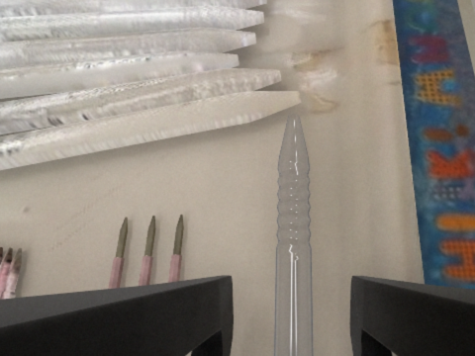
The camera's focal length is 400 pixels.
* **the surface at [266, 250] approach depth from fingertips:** 2.0 centimeters
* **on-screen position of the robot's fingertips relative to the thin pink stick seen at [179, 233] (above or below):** Below
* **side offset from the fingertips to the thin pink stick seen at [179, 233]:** Left: 3.2 centimeters
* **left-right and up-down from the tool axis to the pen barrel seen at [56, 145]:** Left: 6.9 centimeters, up: 3.4 centimeters
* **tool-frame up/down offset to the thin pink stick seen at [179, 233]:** Up: 1.0 centimeters
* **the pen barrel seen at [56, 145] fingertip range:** 8.3 centimeters
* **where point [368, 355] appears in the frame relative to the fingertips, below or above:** Below
